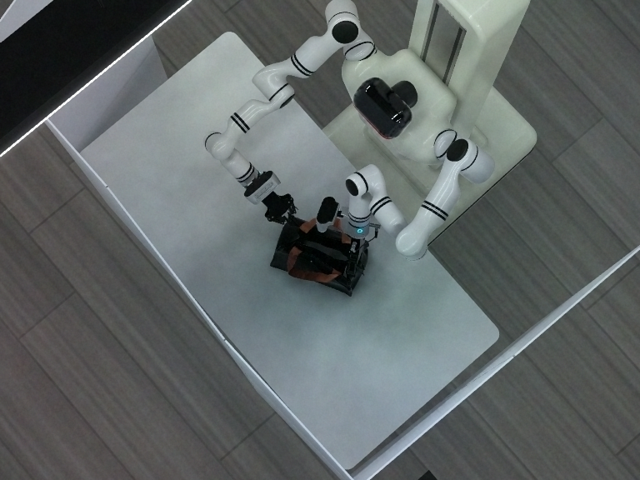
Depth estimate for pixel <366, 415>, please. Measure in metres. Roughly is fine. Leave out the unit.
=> 3.9
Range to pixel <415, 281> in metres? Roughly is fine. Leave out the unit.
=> 4.0
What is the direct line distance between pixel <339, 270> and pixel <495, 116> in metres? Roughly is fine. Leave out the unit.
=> 1.0
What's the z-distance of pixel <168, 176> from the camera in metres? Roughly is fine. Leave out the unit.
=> 4.0
